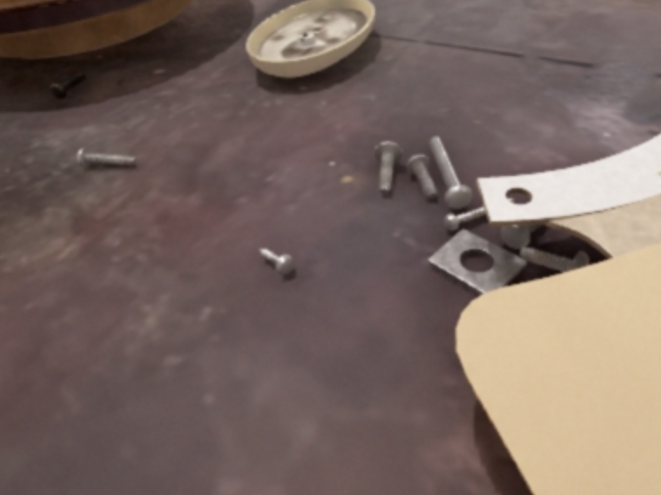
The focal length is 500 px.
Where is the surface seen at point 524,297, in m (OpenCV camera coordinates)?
(0.043, 0.011, 0.112)

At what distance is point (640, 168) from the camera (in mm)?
138

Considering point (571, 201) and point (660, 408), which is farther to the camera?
point (571, 201)

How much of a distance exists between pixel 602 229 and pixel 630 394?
0.149 feet

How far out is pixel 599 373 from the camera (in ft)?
0.323

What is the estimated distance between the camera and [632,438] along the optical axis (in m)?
0.090

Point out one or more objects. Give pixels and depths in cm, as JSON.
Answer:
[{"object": "round cream cap", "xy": [293, 42], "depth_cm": 25.6}, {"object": "stubby bolt", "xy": [417, 162], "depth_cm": 17.7}, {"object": "long bolt", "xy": [457, 190], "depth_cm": 16.0}, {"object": "square metal washer", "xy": [483, 279], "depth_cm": 14.1}]

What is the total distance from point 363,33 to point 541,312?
184mm

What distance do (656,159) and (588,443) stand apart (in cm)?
9.0

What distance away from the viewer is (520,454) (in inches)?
3.38

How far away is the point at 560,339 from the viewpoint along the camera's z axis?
0.104m

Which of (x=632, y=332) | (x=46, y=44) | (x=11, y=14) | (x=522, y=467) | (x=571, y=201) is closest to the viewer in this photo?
(x=522, y=467)

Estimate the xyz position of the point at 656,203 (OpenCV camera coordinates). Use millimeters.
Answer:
(84, -12, 129)

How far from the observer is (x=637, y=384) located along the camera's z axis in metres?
0.097

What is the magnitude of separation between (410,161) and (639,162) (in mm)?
68

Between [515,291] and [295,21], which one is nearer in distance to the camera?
[515,291]

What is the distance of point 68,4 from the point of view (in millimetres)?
229

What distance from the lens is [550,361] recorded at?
0.328ft
